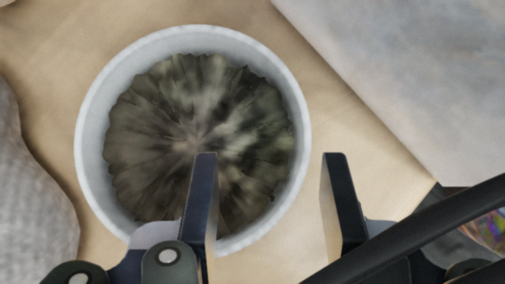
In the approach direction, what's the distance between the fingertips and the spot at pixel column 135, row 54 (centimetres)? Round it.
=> 4 cm
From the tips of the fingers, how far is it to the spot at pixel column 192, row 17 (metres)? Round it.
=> 0.11 m
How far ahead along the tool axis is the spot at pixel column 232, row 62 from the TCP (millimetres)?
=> 62 mm
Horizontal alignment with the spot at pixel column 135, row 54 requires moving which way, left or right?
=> left
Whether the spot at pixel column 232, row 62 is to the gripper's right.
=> no
